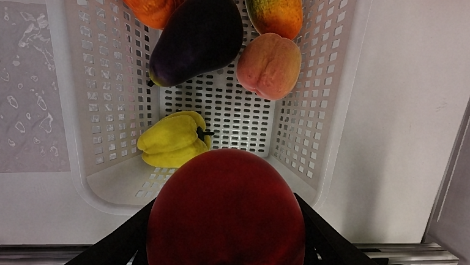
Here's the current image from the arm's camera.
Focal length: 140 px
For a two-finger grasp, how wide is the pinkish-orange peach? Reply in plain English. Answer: I'd estimate 0.071 metres.
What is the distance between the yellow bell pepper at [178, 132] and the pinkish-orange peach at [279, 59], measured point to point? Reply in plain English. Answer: Best guess: 0.135 metres.
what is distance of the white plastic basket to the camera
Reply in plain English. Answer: Looks like 0.163 metres.
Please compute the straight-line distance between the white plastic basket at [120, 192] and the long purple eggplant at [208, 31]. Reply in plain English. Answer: approx 0.200 metres
